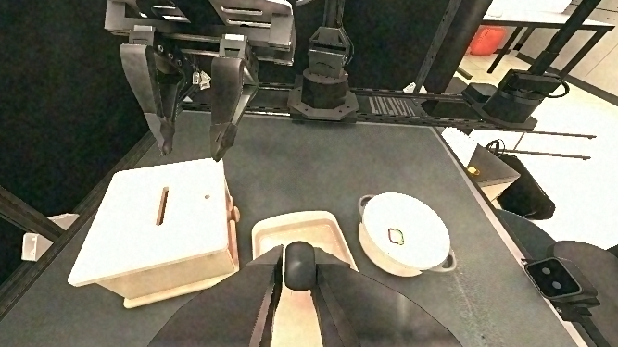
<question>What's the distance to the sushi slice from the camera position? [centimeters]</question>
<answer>32.5 centimetres.</answer>
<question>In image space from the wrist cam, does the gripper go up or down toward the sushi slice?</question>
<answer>Down.</answer>
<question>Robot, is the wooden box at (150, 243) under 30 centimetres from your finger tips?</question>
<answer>Yes.</answer>
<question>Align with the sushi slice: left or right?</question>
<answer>Right.</answer>
